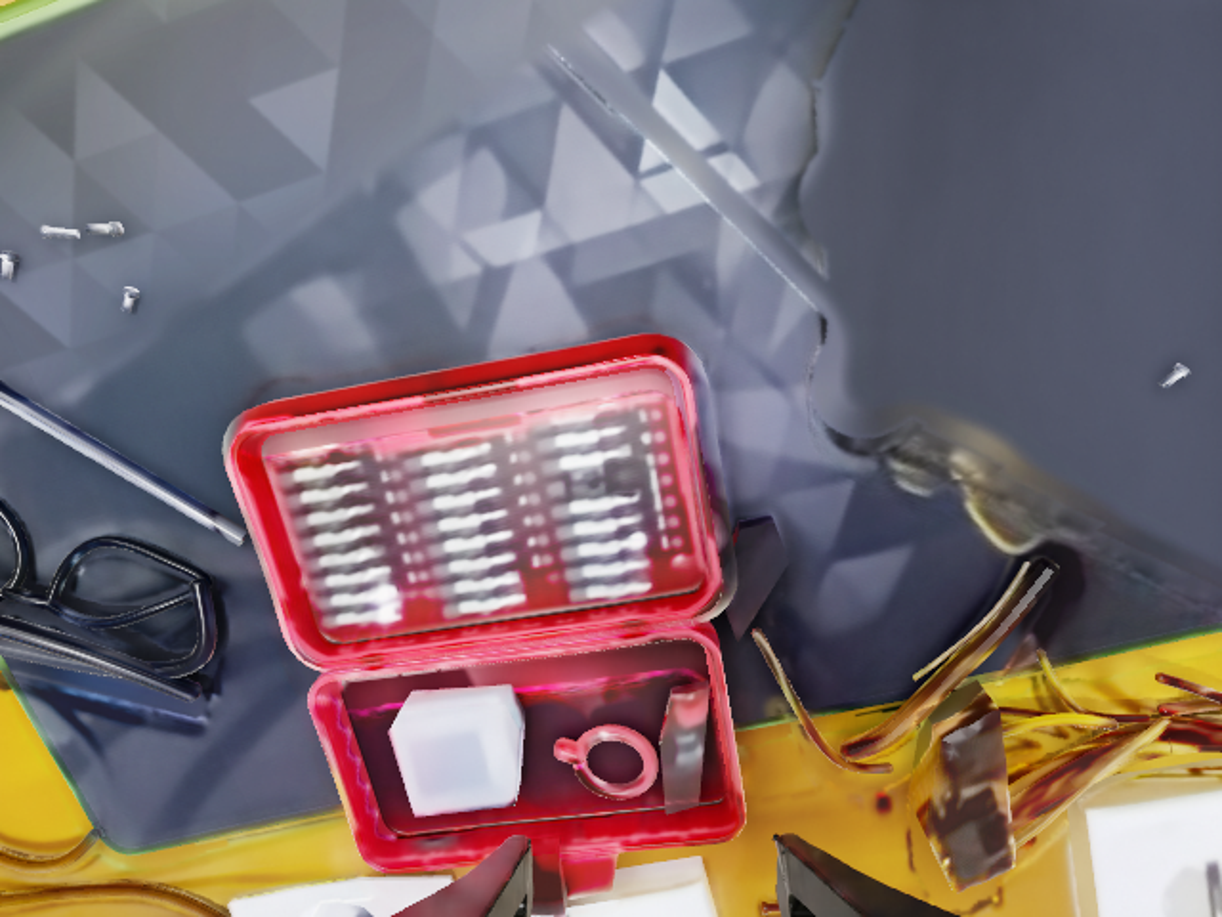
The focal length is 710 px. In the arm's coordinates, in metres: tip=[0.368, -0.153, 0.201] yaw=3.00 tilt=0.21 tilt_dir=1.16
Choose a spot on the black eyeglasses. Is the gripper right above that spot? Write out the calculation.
Black eyeglasses: at (92, 654)
Going straight down, the gripper lands at: (654, 625)
Gap right in the image ≈ -0.218 m
Gap up in the image ≈ -0.018 m
Image right, in the arm's axes = (cos(yaw), sin(yaw)) = (cos(3.00), sin(3.00)) = (-0.990, 0.141)
Image up, in the arm's axes = (-sin(yaw), cos(yaw)) = (-0.141, -0.990)
Move = gap right · image right + gap up · image up = -0.218 · (-0.990, 0.141) + (-0.018) · (-0.141, -0.990) = (0.218, -0.013) m
Goal = tip + move = (0.368, -0.153) + (0.218, -0.013) = (0.586, -0.166) m
Distance to move = √(0.218² + (-0.013)²) = 0.218 m
Lined up (within 0.02 m)? 0.218 ≥ 0.02, so no
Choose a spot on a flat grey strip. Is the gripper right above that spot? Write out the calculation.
Flat grey strip: at (690, 715)
Going straight down, the gripper lands at: (654, 625)
Gap right in the image ≈ 0.015 m
Gap up in the image ≈ -0.042 m
Image right, in the arm's axes = (cos(yaw), sin(yaw)) = (cos(3.00), sin(3.00)) = (-0.990, 0.141)
Image up, in the arm's axes = (-sin(yaw), cos(yaw)) = (-0.141, -0.990)
Move = gap right · image right + gap up · image up = 0.015 · (-0.990, 0.141) + (-0.042) · (-0.141, -0.990) = (-0.009, 0.044) m
Goal = tip + move = (0.368, -0.153) + (-0.009, 0.044) = (0.359, -0.109) m
Distance to move = √((-0.009)² + 0.044²) = 0.045 m
Lined up (within 0.02 m)? 0.045 ≥ 0.02, so no
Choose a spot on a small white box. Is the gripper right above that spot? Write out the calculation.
Small white box: at (474, 746)
Going straight down, the gripper lands at: (654, 625)
Gap right in the image ≈ -0.070 m
Gap up in the image ≈ -0.054 m
Image right, in the arm's axes = (cos(yaw), sin(yaw)) = (cos(3.00), sin(3.00)) = (-0.990, 0.141)
Image up, in the arm's axes = (-sin(yaw), cos(yaw)) = (-0.141, -0.990)
Move = gap right · image right + gap up · image up = -0.070 · (-0.990, 0.141) + (-0.054) · (-0.141, -0.990) = (0.077, 0.044) m
Goal = tip + move = (0.368, -0.153) + (0.077, 0.044) = (0.445, -0.109) m
Distance to move = √(0.077² + 0.044²) = 0.089 m
Lined up (within 0.02 m)? 0.089 ≥ 0.02, so no
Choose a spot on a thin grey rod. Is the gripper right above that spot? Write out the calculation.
Thin grey rod: at (56, 430)
Going straight down, the gripper lands at: (654, 625)
Gap right in the image ≈ -0.226 m
Gap up in the image ≈ 0.068 m
Image right, in the arm's axes = (cos(yaw), sin(yaw)) = (cos(3.00), sin(3.00)) = (-0.990, 0.141)
Image up, in the arm's axes = (-sin(yaw), cos(yaw)) = (-0.141, -0.990)
Move = gap right · image right + gap up · image up = -0.226 · (-0.990, 0.141) + 0.068 · (-0.141, -0.990) = (0.214, -0.099) m
Goal = tip + move = (0.368, -0.153) + (0.214, -0.099) = (0.582, -0.252) m
Distance to move = √(0.214² + (-0.099)²) = 0.236 m
Lined up (within 0.02 m)? 0.236 ≥ 0.02, so no
